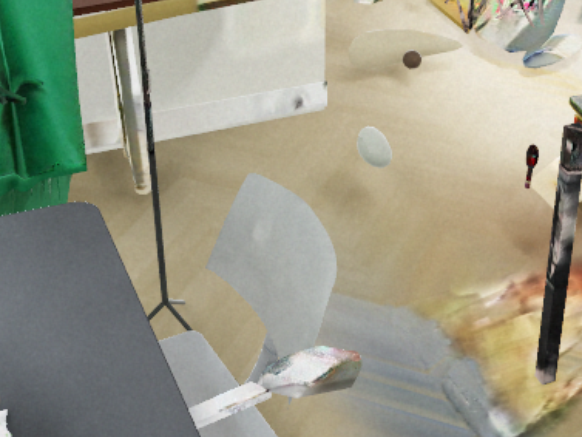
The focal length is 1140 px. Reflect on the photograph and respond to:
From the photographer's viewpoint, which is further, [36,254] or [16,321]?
[36,254]

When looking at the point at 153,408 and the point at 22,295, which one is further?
the point at 22,295

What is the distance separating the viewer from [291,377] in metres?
2.053

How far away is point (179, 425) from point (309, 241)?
520 millimetres

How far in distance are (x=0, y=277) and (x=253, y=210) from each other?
52.7 centimetres

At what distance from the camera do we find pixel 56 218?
2.345 meters

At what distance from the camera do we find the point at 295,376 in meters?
2.055

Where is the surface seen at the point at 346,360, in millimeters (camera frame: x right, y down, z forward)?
(103, 263, 2102)

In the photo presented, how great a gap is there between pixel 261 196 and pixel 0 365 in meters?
0.653

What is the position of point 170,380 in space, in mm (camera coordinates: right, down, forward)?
(-204, 275, 1937)

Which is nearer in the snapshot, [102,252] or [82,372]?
[82,372]

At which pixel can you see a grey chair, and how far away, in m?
[270,249], 2.336 m

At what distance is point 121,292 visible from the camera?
2139mm

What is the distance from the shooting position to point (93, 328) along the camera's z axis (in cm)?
205.4

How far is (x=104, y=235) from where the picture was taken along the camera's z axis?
2294mm

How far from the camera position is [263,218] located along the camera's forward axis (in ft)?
7.729

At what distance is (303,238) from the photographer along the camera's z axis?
224.4 cm

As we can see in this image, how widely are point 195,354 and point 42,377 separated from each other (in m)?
0.550
